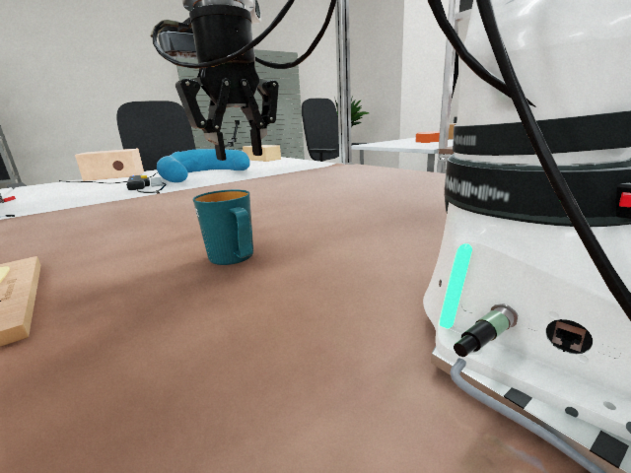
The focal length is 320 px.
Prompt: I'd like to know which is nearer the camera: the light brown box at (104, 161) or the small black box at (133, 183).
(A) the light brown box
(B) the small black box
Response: (B) the small black box

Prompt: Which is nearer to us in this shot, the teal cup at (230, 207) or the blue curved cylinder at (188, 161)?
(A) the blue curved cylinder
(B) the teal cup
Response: (B) the teal cup

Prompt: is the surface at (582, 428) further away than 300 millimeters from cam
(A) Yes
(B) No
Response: (B) No

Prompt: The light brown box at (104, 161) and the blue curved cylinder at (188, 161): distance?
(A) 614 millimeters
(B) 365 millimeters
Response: (B) 365 millimeters

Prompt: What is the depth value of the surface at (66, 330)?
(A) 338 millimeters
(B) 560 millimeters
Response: (A) 338 millimeters

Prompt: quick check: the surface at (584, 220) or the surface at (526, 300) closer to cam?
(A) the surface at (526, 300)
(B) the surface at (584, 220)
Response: (B) the surface at (584, 220)

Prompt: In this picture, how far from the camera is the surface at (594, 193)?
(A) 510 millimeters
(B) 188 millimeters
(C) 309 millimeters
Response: (B) 188 millimeters

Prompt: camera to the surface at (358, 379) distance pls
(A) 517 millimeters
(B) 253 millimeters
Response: (B) 253 millimeters

